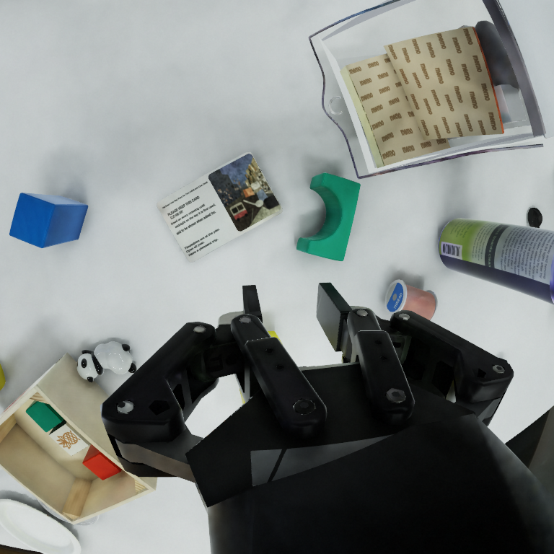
Which side of the fingers is pixel (495, 294) on, and how far over in inches? Roughly is fine.

11 inches to the right

Determine the axial distance between the fingertips and the printed card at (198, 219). (in inches) Roughly is fine.

3 inches

Point the gripper at the green arch block at (336, 225): going by the camera picture, up or down?

Up

quick check: the green arch block at (336, 225) left or right of the tool tip

Right

Sideways, where's the printed card compared to the fingertips in inches? Roughly is fine.

2 inches to the left

How far should I advance the hand so its fingertips are level with pixel (495, 294) in inches? Roughly is fine.

3 inches

Which horizontal and vertical shift centers the end effector on the blue block at (32, 228) in inches? Roughly is fine.

6 inches to the left; 2 inches up

